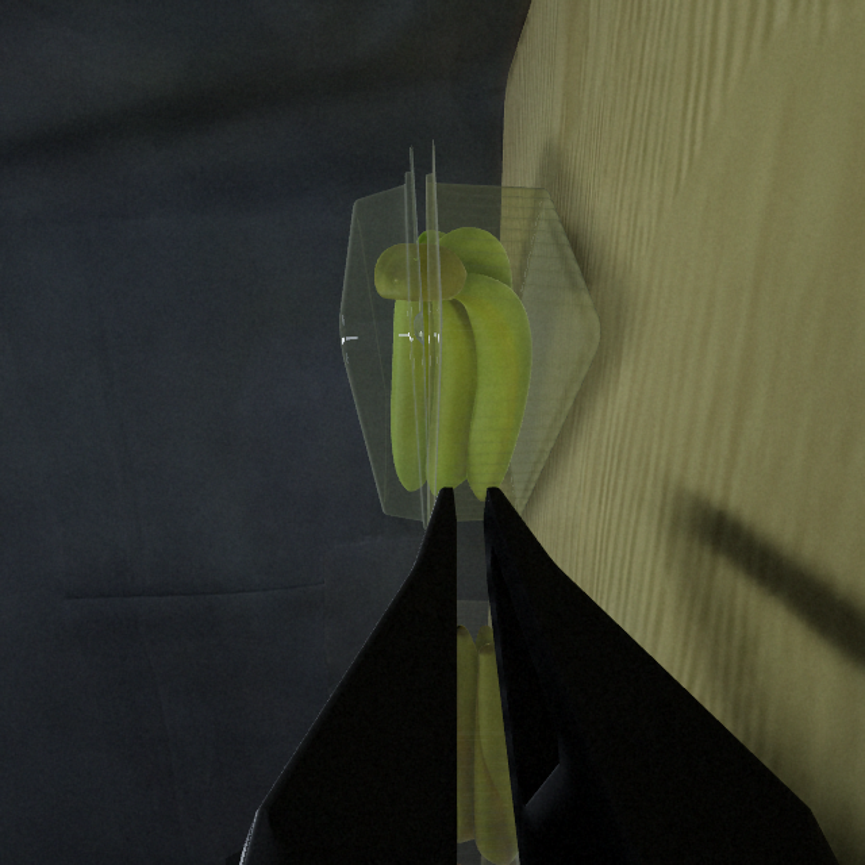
the clear plastic clamshell container located at (502, 262) left-right relation to gripper: right
the surface at (423, 33) separation from fingertips: 12 inches
the surface at (342, 368) left/right of gripper: left
the surface at (30, 33) offset left or right of the gripper: left by 10 inches
the clear plastic clamshell container located at (502, 262) offset from the gripper tips along pointing direction: 4 inches
the surface at (30, 33) distance along gripper axis: 11 inches
